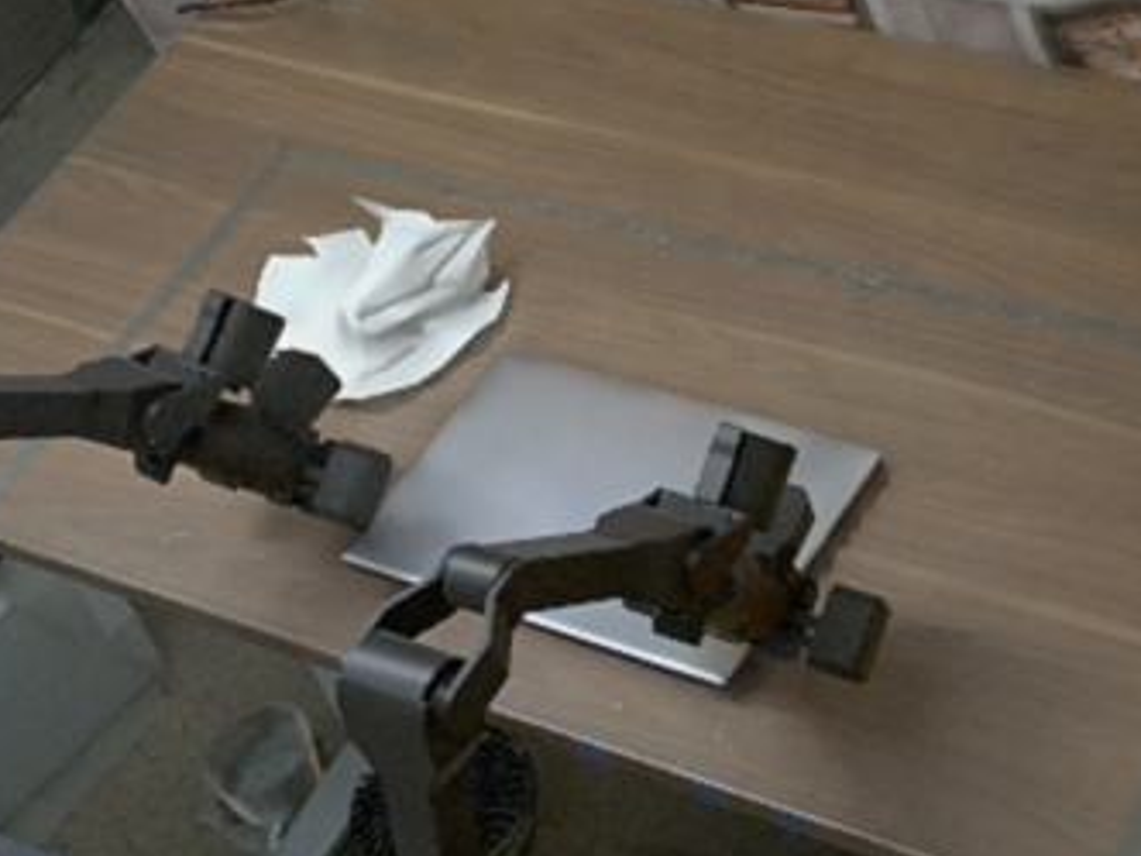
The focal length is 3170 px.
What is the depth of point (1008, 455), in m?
2.358
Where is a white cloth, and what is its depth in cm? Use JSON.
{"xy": [396, 335], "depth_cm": 257.4}
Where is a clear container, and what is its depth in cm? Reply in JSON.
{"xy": [262, 747], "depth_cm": 351.5}
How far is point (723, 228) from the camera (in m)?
2.608
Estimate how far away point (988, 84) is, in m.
2.644
